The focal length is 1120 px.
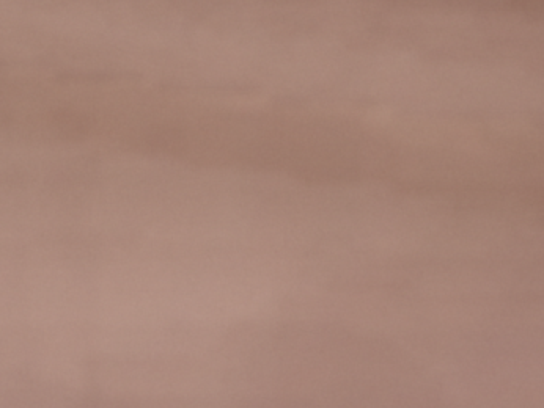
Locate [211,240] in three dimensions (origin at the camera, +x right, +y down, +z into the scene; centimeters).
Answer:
(-0.4, 0.3, 8.1)

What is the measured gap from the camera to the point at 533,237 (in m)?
0.081

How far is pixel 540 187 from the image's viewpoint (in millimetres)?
81

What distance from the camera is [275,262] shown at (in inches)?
3.18

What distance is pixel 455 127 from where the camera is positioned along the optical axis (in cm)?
8.1

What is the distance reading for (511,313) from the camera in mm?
80

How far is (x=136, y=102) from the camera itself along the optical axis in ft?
0.268

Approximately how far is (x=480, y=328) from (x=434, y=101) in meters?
0.017

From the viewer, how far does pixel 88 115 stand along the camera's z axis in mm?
82

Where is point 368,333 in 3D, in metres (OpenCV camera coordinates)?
(0.007, 0.009, 0.080)

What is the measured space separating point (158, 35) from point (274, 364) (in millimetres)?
25

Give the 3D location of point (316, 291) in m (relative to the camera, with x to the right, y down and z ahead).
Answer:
(0.003, 0.006, 0.081)

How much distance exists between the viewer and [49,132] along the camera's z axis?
0.081m

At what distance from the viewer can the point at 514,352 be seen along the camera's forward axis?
0.080 m
